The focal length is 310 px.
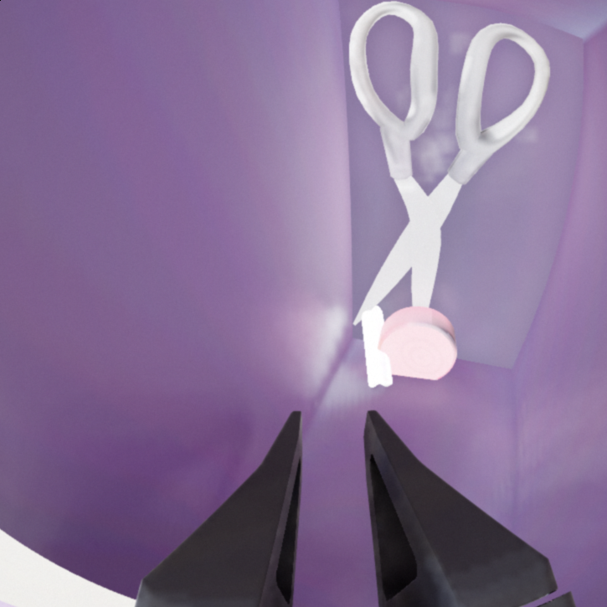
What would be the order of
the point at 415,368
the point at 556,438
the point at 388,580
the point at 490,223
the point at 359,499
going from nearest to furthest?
the point at 388,580 → the point at 556,438 → the point at 359,499 → the point at 490,223 → the point at 415,368

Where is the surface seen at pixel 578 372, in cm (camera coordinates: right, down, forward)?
(10.3, 2.4, 8.2)

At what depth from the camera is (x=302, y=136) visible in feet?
0.34

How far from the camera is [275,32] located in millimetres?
73

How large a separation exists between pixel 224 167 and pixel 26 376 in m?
0.06

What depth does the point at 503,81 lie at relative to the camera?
0.10 meters

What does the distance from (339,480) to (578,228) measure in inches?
6.31

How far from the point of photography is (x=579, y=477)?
5.8 cm

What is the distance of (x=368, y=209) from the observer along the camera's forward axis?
6.40 inches

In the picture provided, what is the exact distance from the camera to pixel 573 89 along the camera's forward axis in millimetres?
80

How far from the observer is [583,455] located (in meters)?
0.06

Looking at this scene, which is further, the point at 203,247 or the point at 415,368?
the point at 415,368

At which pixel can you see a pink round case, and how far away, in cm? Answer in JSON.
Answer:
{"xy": [407, 345], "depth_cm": 16.5}

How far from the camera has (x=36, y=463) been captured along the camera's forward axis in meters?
0.03

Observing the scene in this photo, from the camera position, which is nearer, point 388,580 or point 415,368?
point 388,580

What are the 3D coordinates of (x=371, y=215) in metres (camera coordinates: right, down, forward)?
(0.037, -0.049, 0.164)

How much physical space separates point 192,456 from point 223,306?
4.2 centimetres
